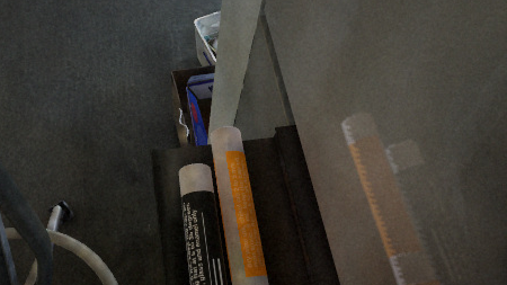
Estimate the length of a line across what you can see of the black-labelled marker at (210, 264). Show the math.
True size ≈ 1.7 cm
Edge pixels: (188, 268), (224, 263)
Apparent size = sqrt((224 - 188)^2 + (268 - 263)^2) = 36 px
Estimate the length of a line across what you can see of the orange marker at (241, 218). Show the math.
True size ≈ 1.6 cm
Edge pixels: (223, 221), (255, 216)
Apparent size = sqrt((255 - 223)^2 + (221 - 216)^2) = 32 px
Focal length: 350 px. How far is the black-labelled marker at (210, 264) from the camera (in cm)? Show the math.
Distance from the camera = focal length * true size / apparent size = 350 * 1.7 / 36 = 16.5 cm
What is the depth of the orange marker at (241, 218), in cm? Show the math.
Distance from the camera = focal length * true size / apparent size = 350 * 1.6 / 32 = 17.5 cm
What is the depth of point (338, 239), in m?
0.159
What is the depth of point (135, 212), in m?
1.094
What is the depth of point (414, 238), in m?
0.108
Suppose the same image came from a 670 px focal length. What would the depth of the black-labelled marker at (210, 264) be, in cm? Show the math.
Distance from the camera = focal length * true size / apparent size = 670 * 1.7 / 36 = 31.6 cm
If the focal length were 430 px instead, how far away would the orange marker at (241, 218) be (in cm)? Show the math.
Distance from the camera = focal length * true size / apparent size = 430 * 1.6 / 32 = 21.5 cm
